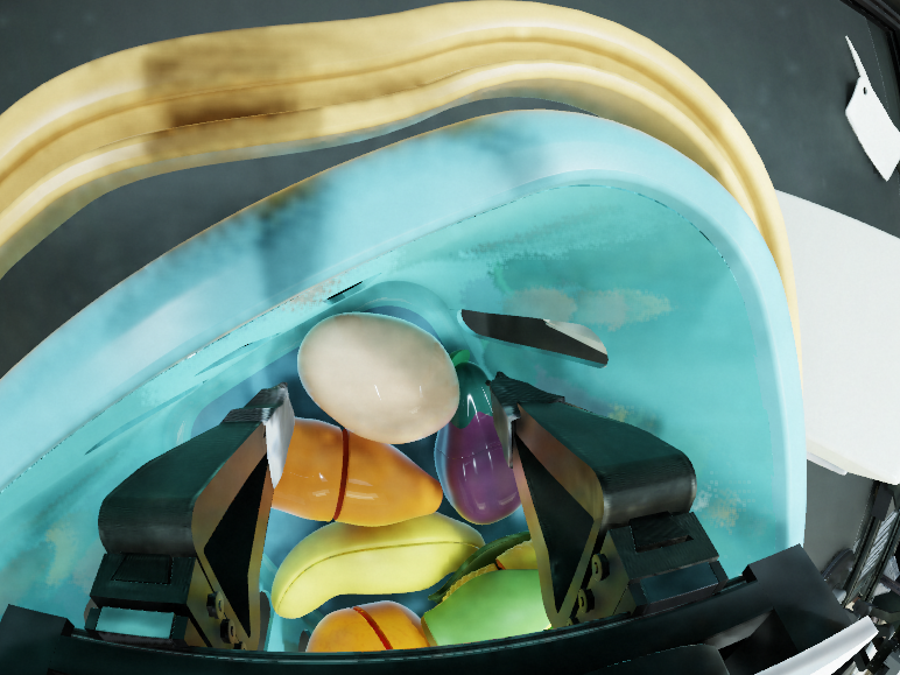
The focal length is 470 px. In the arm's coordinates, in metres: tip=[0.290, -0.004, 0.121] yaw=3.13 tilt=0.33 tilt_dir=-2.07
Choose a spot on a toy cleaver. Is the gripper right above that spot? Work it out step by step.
Toy cleaver: at (869, 120)
Spot straight below the gripper: (376, 369)
Error right in the image ≈ 0.386 m
Error up in the image ≈ 0.156 m
Image right, in the arm's axes = (cos(yaw), sin(yaw)) = (cos(3.13), sin(3.13)) = (-1.000, 0.012)
Image up, in the arm's axes = (-sin(yaw), cos(yaw)) = (-0.012, -1.000)
Move = error right * image right + error up * image up = 0.386 * (-1.000, 0.012) + 0.156 * (-0.012, -1.000) = (-0.388, -0.151) m
Goal = tip + move = (0.290, -0.004) + (-0.388, -0.151) = (-0.098, -0.155) m
Distance to move = sqrt((-0.388)^2 + (-0.151)^2) = 0.416 m
Lined up (within 0.02 m)? 0.416 >= 0.02, so no
